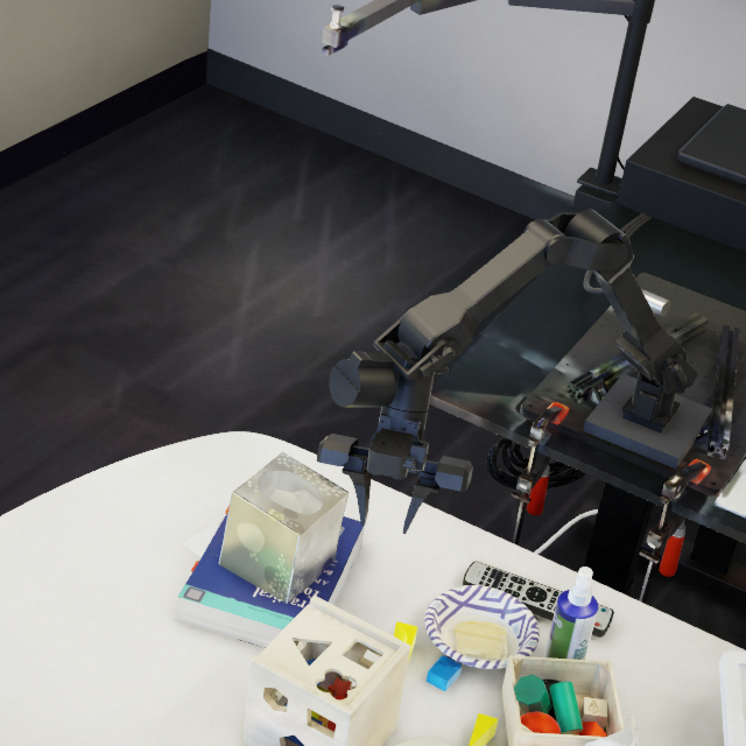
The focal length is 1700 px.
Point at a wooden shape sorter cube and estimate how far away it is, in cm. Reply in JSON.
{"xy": [312, 625], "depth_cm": 204.8}
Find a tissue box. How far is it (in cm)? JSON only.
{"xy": [298, 506], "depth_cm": 216.5}
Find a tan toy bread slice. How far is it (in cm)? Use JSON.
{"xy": [477, 634], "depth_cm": 223.5}
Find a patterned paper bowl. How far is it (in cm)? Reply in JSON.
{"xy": [518, 639], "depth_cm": 224.2}
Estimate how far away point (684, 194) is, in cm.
285.3
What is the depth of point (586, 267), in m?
2.070
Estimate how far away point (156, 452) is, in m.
2.487
